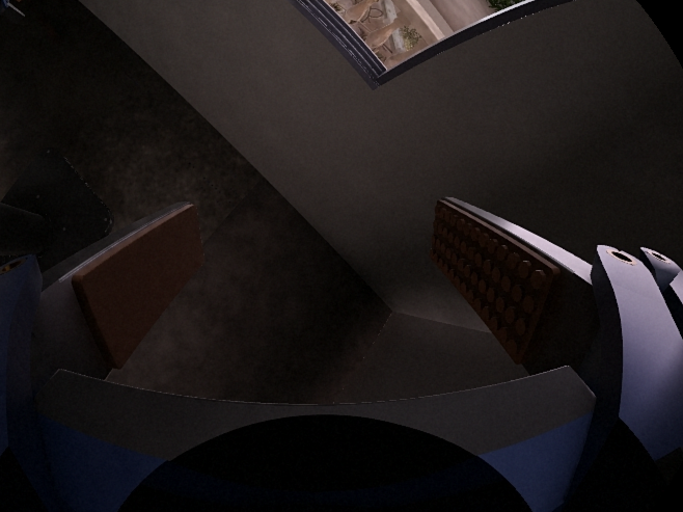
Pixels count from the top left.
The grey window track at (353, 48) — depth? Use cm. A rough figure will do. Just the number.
67
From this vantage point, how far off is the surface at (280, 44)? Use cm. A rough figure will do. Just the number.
73
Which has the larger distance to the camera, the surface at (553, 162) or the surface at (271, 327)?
surface at (271, 327)
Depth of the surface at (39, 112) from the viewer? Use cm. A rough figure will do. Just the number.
77
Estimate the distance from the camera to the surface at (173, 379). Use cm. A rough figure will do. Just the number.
129
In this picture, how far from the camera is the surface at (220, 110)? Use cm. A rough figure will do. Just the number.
123
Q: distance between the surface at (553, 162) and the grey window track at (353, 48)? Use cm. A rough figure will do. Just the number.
62
